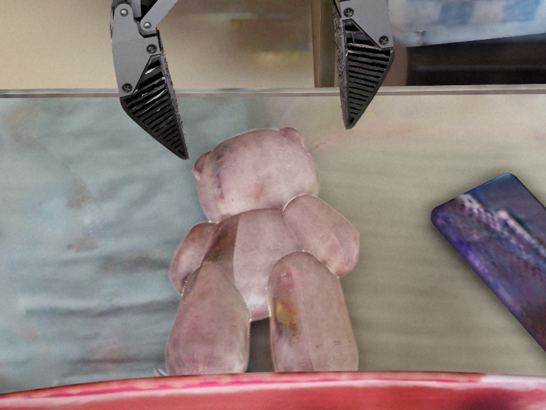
- I need to know: is the pink plush bear at (x=228, y=286) over 140 cm from the camera? Reply YES or NO.
- NO.
- What's the as-the-crow-flies distance from the pink plush bear at (x=228, y=286) to the dark purple flat case at (x=489, y=242)?
- 15.1 cm or so.
- Tell me the distance from the viewpoint to pixel (x=511, y=316).
- I'd say 78.0 cm.
- Distance from pixel (x=176, y=226) to pixel (x=504, y=198)?
- About 18.2 cm.
- Compute the norm of the vector from pixel (x=511, y=316) to pixel (x=454, y=97).
- About 16.2 cm.
- In terms of distance from the camera, does pixel (x=155, y=407) exceed the dark purple flat case at (x=489, y=242)? Reply YES or NO.
- NO.
- Please tell me the depth of pixel (x=11, y=108) as seen from the camera.
- Roughly 87.9 cm.
